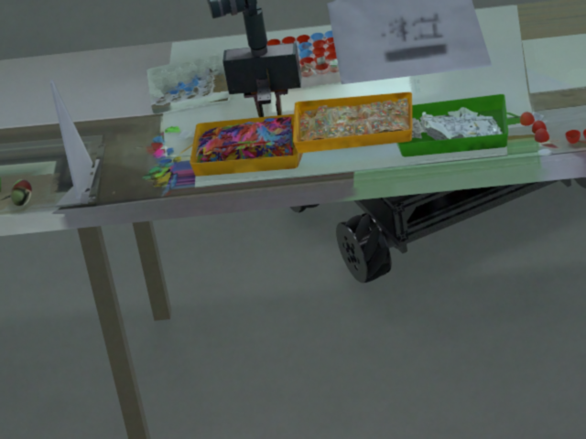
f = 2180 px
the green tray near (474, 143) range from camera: 4.38 m.
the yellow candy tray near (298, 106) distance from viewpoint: 4.50 m.
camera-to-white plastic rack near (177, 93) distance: 4.70 m.
